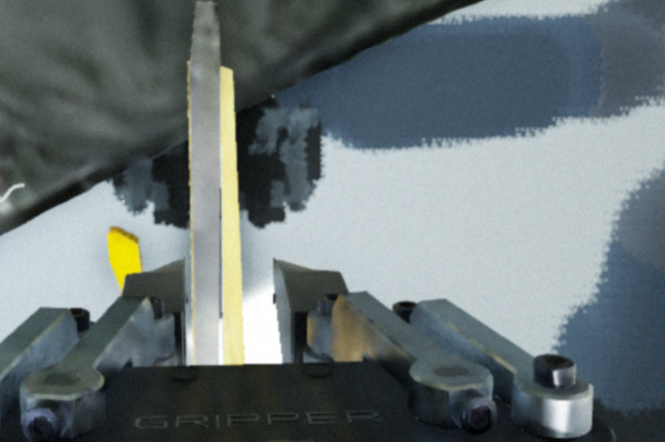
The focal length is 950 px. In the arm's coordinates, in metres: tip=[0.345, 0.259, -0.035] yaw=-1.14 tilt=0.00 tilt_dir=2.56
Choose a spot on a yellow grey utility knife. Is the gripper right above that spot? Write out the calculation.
Yellow grey utility knife: pixel (215, 246)
Going straight down, the gripper lands at: (225, 250)
Error right in the picture ≈ -0.003 m
Error up in the picture ≈ 0.000 m
Picture right, in the arm's axes = (cos(yaw), sin(yaw)) = (cos(-1.14), sin(-1.14)) = (0.418, -0.909)
Picture up, in the arm's axes = (-sin(yaw), cos(yaw)) = (0.909, 0.418)
Move = error right * picture right + error up * picture up = -0.003 * (0.418, -0.909) + 0.000 * (0.909, 0.418) = (-0.001, 0.003) m
Goal = tip + move = (0.345, 0.259) + (-0.001, 0.003) = (0.344, 0.262) m
Distance to move = sqrt((-0.001)^2 + 0.003^2) = 0.003 m
Lined up (within 0.02 m)? 0.003 < 0.02, so yes
